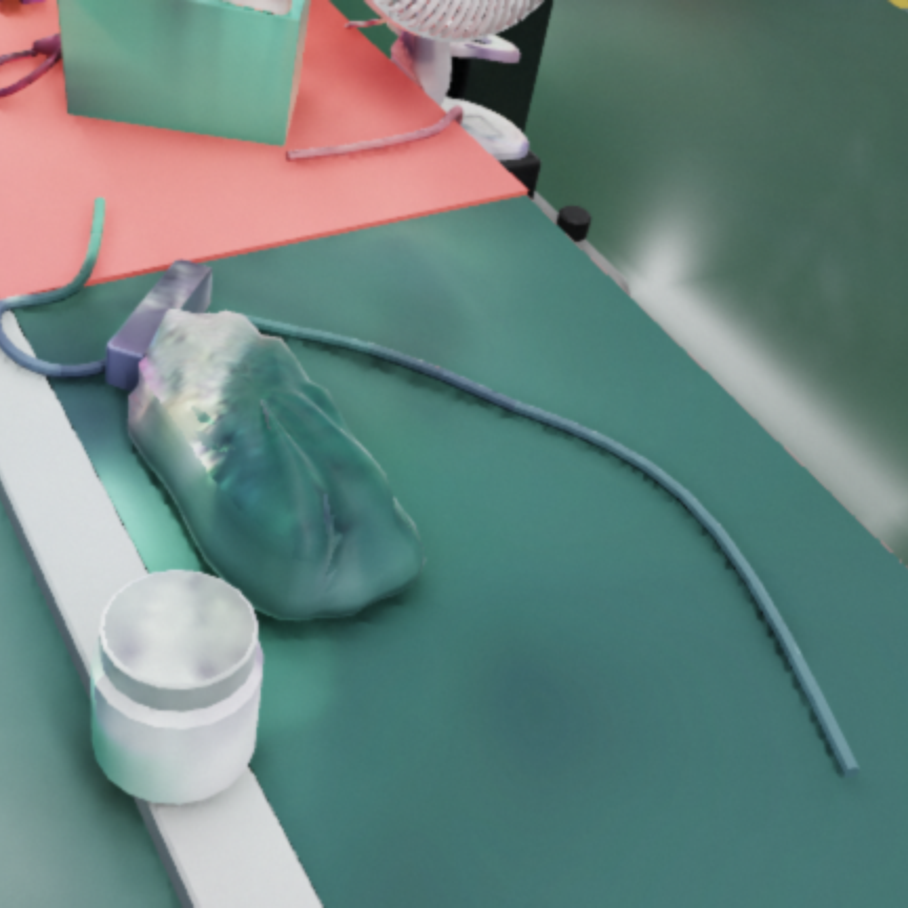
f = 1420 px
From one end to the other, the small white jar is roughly 3.0 in.
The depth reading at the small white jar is 17.2 in.
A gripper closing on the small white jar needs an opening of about 2.1 in.
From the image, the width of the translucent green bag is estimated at 3.0 in.
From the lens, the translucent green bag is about 20.5 in away.
